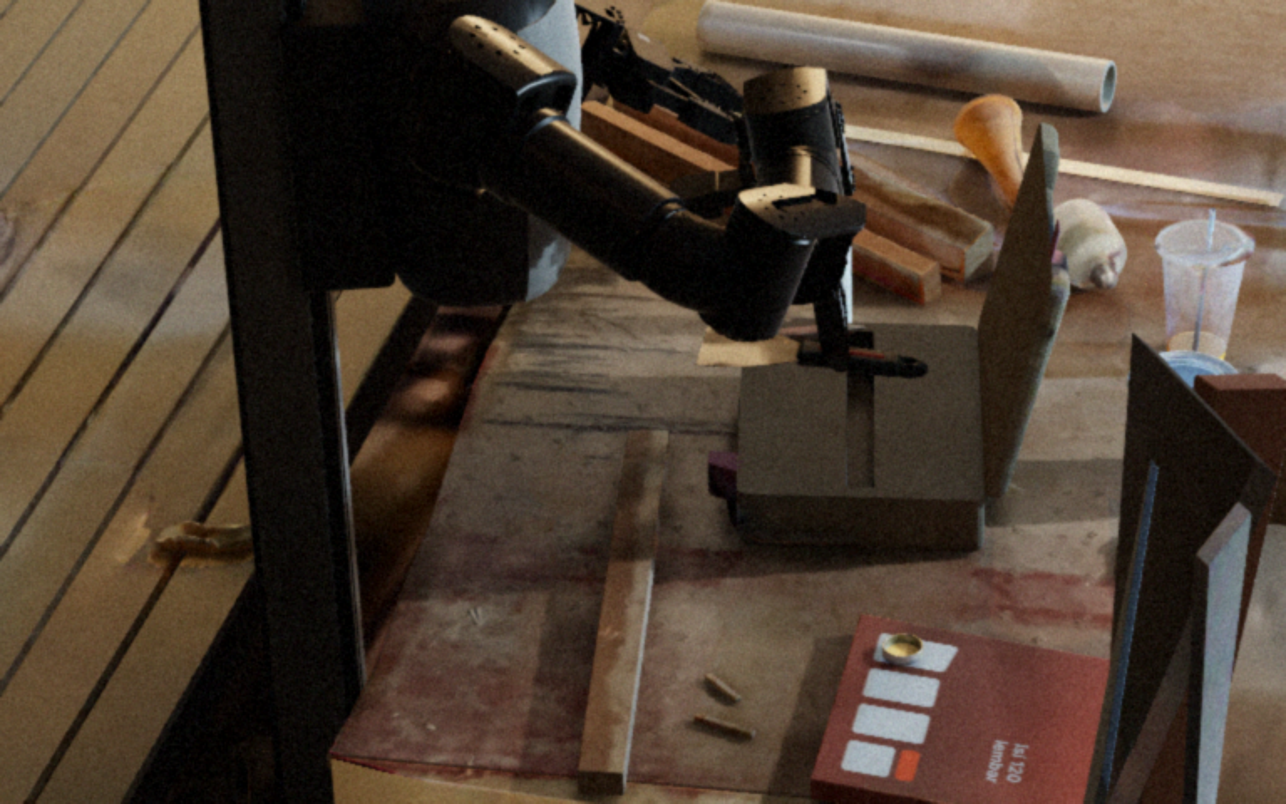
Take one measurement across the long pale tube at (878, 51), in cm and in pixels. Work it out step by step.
Real size ≈ 50.6 cm
Edge pixels: (696, 24), (1115, 87)
Size in pixels = √((1115 - 696)² + (87 - 24)²) = 424 px
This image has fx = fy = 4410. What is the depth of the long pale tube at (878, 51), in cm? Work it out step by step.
Distance from the camera = focal length × real size / size in pixels = 4410 × 50.6 / 424 = 526.3 cm
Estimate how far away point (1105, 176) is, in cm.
490.3
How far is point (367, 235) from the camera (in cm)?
411.8
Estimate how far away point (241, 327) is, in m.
4.178
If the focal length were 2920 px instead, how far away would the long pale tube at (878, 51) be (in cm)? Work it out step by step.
Distance from the camera = focal length × real size / size in pixels = 2920 × 50.6 / 424 = 348.5 cm
